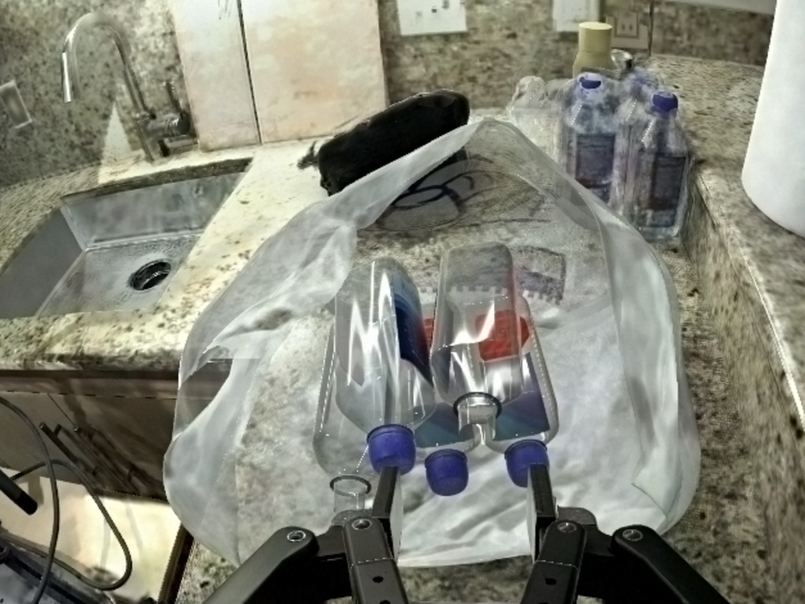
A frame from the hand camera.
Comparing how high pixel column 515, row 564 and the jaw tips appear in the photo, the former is lower.
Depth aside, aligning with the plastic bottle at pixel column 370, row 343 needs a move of 67mm left and 2mm up.
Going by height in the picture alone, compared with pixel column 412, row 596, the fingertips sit higher.
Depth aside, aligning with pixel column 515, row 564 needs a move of 36mm right and 157mm down.
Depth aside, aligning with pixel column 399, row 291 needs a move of 51mm left and 30mm up.
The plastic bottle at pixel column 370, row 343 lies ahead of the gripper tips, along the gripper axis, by 190mm.
